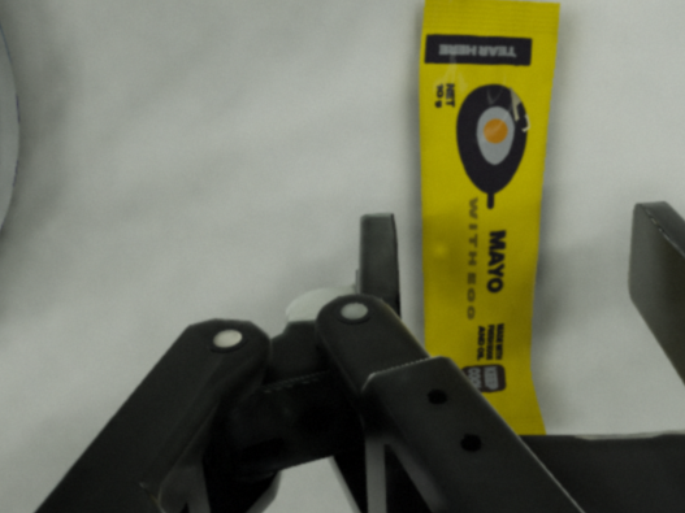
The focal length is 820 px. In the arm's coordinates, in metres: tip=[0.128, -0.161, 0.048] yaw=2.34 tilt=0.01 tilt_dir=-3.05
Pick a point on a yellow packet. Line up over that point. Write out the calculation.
Yellow packet: pixel (507, 121)
Spot straight below the gripper: (501, 233)
Error right in the picture ≈ 0.001 m
Error up in the picture ≈ 0.025 m
Picture right, in the arm's axes = (cos(yaw), sin(yaw)) = (cos(2.34), sin(2.34)) = (-0.696, 0.718)
Picture up, in the arm's axes = (-sin(yaw), cos(yaw)) = (-0.718, -0.696)
Move = error right · picture right + error up · picture up = 0.001 · (-0.696, 0.718) + 0.025 · (-0.718, -0.696) = (-0.019, -0.017) m
Goal = tip + move = (0.128, -0.161) + (-0.019, -0.017) = (0.109, -0.178) m
Distance to move = √((-0.019)² + (-0.017)²) = 0.025 m
Lined up already (within 0.02 m)? 0.025 ≥ 0.02, so no
